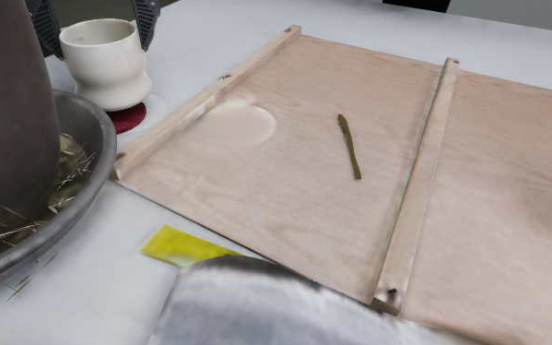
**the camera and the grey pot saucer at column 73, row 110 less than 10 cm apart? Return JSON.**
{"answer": false}

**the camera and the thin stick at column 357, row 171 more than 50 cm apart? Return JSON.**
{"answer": false}

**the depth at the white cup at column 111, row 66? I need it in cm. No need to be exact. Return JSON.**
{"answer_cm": 35}

